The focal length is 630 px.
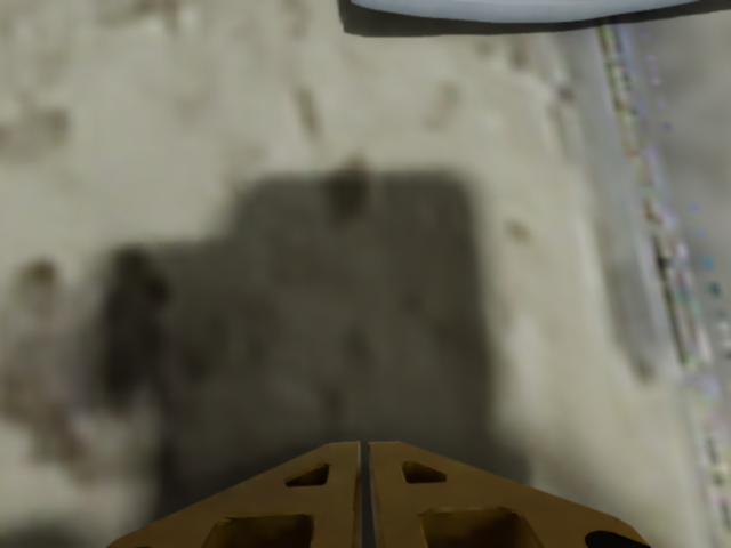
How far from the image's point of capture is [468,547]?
7.3 cm

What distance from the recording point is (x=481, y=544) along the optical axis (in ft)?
0.238

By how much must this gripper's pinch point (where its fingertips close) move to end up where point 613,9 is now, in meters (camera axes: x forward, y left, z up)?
(0.020, -0.045, 0.076)

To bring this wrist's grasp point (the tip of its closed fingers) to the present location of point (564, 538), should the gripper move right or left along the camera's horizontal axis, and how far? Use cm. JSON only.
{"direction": "right", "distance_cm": 2.0}

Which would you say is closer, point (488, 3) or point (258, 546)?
point (258, 546)

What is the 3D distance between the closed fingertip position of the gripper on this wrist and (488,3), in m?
0.080

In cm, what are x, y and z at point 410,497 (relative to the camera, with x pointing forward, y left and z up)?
(7.2, -0.5, -2.6)

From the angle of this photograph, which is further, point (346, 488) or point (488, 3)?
point (488, 3)

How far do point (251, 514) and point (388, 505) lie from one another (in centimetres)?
1.5

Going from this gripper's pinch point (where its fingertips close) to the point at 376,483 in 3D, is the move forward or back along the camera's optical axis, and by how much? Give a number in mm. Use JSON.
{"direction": "back", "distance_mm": 17}

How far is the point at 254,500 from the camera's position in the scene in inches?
2.89

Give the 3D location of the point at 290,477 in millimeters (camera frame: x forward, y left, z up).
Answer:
(79, 9, -25)

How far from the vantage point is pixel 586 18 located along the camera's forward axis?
11.5 cm

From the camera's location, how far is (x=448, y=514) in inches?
2.75

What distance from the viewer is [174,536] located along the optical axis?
0.066 metres

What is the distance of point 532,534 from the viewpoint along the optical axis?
2.53 inches

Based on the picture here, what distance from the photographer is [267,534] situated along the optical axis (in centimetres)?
7.2

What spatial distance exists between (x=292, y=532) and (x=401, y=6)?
83 mm

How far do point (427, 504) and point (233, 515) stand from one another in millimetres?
22

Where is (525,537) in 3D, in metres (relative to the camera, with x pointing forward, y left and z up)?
(0.066, -0.017, -0.028)

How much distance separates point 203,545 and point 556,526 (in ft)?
0.118

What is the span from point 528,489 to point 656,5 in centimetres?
9.1

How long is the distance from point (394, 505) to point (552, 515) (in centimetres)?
1.7

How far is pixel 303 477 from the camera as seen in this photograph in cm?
8.1
